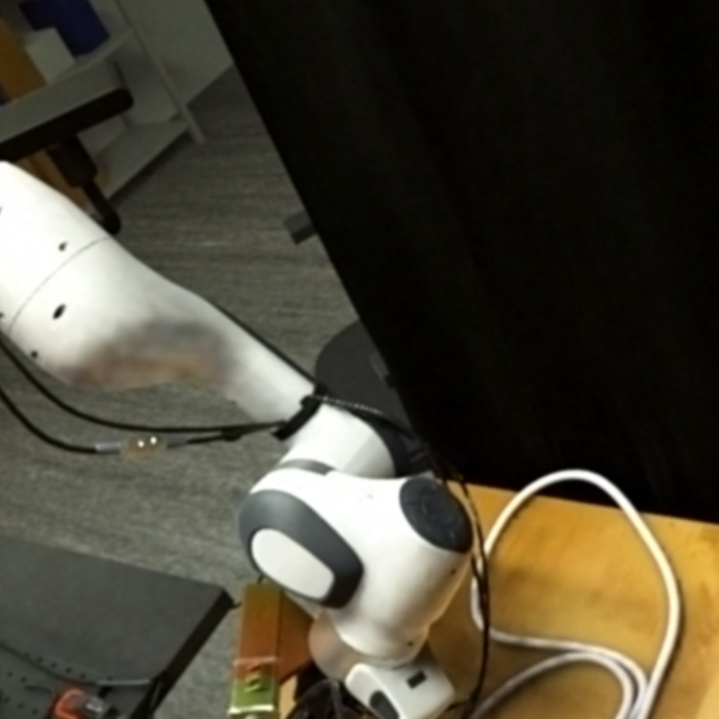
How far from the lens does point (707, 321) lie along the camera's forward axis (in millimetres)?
916

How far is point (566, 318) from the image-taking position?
1.063m

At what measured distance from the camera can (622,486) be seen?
1.183 m

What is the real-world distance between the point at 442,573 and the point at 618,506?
47.1cm

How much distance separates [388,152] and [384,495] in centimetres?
36.0

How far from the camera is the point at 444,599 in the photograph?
0.812 metres

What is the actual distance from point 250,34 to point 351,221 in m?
0.200

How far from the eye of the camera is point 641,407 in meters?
1.076

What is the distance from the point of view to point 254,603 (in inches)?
35.91

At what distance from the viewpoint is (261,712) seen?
2.709 feet

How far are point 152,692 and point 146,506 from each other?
5.862ft

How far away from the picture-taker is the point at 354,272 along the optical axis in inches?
44.76

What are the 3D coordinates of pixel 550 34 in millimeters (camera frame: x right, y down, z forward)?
(149, -250, 848)

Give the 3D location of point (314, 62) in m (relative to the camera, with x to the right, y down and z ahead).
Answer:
(-0.038, -0.260, 0.978)

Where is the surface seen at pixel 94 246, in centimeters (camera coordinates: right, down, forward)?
(-19.5, -8.2, 82.8)

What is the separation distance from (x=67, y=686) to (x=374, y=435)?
1.534 ft

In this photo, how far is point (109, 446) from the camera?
853 mm
